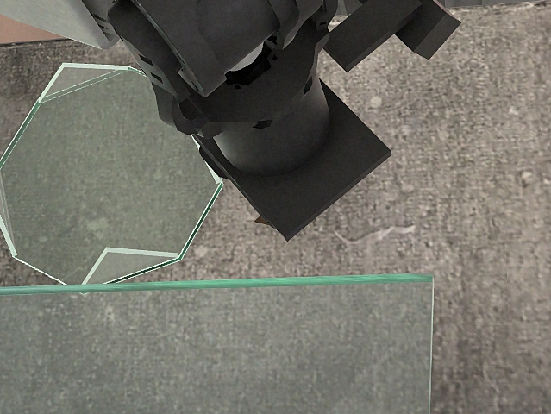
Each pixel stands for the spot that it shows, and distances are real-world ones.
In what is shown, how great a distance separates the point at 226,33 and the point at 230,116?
6.5 cm

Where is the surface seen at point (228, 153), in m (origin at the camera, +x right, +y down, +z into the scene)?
(-0.022, -0.025, 0.448)

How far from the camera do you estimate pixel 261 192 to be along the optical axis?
0.459 m

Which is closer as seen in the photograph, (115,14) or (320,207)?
(115,14)

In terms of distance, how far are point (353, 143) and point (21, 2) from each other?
16.6 centimetres

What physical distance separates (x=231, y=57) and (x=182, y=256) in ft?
0.818

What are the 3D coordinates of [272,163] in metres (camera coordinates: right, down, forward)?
(-0.001, -0.020, 0.447)

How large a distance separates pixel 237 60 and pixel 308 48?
5.8cm

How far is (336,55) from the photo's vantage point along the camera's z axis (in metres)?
0.460

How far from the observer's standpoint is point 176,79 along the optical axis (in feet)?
1.179

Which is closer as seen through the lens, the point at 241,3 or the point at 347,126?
the point at 241,3

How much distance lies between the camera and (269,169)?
453 millimetres

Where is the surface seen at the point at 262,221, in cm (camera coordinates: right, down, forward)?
(-0.8, 0.8, 56.3)

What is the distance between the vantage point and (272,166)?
0.450 metres

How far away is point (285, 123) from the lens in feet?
1.368

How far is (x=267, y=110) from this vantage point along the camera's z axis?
40.0 cm

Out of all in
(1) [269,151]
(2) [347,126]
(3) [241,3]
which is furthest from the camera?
(2) [347,126]

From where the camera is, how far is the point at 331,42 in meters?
0.463

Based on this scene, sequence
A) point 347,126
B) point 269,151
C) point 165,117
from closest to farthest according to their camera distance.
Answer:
point 165,117
point 269,151
point 347,126

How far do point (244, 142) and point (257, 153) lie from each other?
12mm

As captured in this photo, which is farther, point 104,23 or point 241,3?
point 104,23

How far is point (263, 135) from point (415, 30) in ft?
0.336

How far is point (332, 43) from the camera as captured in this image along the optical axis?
46.3 cm
